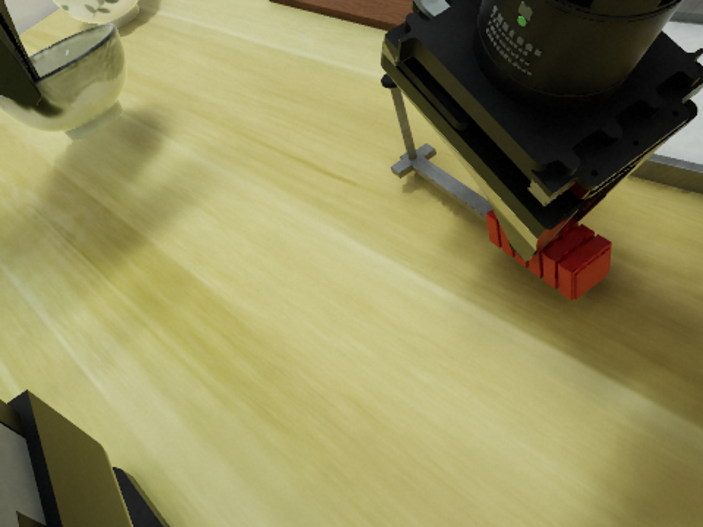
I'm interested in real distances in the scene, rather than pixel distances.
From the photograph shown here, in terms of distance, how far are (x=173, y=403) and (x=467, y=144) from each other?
0.728ft

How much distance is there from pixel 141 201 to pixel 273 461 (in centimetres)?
26.2

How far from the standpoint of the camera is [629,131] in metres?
0.212

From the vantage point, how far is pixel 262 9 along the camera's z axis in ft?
2.046

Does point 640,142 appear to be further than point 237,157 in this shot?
No

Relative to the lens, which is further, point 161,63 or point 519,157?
point 161,63

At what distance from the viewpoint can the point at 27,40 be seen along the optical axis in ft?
2.512

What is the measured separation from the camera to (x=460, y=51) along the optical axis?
216 mm

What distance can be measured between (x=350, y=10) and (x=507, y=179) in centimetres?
38.3

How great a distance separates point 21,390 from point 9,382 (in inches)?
0.55

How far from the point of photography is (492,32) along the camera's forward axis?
0.641ft

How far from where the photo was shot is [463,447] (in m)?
0.276

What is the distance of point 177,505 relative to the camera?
0.976 feet

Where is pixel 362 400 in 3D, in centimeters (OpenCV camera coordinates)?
(0.6, 7.1, 30.6)

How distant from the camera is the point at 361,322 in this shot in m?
0.336

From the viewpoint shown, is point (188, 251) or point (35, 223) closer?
point (188, 251)

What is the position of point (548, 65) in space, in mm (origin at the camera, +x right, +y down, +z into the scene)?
(62, -62, 187)
